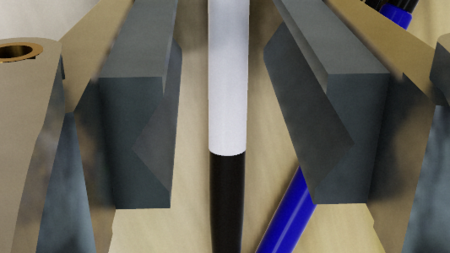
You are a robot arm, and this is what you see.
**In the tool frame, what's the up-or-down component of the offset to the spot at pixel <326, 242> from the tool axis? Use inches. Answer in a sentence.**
For the arm to point straight at the spot at pixel <326, 242>, its up/down shift in the gripper's own frame is 2.8 inches down.

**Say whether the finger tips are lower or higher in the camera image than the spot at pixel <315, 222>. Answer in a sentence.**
In the camera image, the finger tips appear higher than the spot at pixel <315, 222>.

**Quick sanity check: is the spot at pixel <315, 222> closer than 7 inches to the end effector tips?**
yes

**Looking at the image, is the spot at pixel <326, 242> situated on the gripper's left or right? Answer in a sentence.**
Compared with the jaws, the spot at pixel <326, 242> is off to the right.

